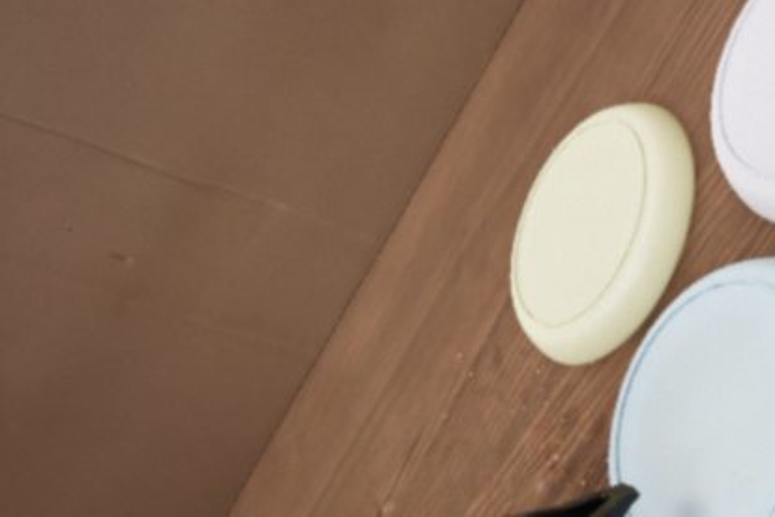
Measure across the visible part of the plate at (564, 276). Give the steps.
Real span: about 17.7 cm
Edge pixels: (541, 352), (663, 108)
Span in the image = sqrt((663 - 541)^2 + (352 - 108)^2) = 273 px
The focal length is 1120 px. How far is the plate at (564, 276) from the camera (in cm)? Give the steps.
Distance = focal length * real span / span in the image = 1120 * 17.7 / 273 = 72.6 cm
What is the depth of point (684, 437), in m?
0.58
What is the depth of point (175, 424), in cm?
114.1
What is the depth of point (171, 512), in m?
1.20
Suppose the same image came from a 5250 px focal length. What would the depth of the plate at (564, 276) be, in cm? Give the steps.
Distance = focal length * real span / span in the image = 5250 * 17.7 / 273 = 340.4 cm
